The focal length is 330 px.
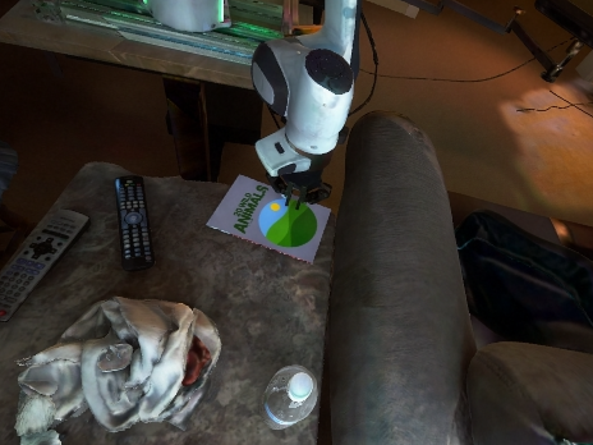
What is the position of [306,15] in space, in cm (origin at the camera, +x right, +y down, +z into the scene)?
(4.3, -62.4, 97.6)

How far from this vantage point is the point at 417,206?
63.2 centimetres

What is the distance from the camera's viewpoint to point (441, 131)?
2.017 m

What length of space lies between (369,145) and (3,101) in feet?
5.229

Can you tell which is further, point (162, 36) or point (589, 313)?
point (162, 36)

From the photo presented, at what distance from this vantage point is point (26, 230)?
1.022 metres

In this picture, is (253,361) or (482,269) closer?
(253,361)

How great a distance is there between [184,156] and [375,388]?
78.6cm

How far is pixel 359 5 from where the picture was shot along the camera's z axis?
0.458 meters

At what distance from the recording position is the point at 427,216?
2.050 ft

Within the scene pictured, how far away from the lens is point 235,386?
0.560 meters

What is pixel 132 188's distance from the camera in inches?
27.31

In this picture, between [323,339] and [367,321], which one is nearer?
[367,321]

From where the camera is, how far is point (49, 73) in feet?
5.585

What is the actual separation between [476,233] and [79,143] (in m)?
1.541

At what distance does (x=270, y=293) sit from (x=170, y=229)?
0.232 m

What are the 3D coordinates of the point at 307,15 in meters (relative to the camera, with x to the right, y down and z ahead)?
(0.047, -0.626, 0.978)
